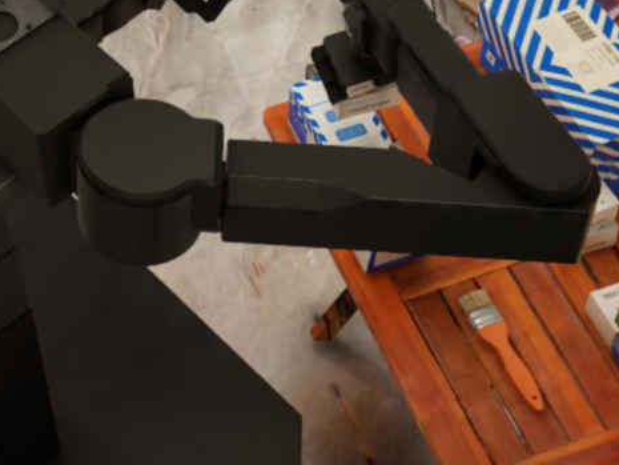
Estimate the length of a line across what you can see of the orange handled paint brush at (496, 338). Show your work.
Physical span ≈ 16.1 cm
Opposite edges: (468, 293), (542, 411)
Span in pixels = sqrt((542 - 468)^2 + (411 - 293)^2) = 139 px
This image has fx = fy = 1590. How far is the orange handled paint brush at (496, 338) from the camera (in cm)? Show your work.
Distance = focal length * physical span / span in pixels = 1590 * 16.1 / 139 = 184.2 cm
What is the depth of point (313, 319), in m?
2.415
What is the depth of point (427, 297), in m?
1.850
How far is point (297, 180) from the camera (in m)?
1.438
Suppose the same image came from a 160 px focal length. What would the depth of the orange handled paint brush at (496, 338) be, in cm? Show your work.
Distance = focal length * physical span / span in pixels = 160 * 16.1 / 139 = 18.5 cm
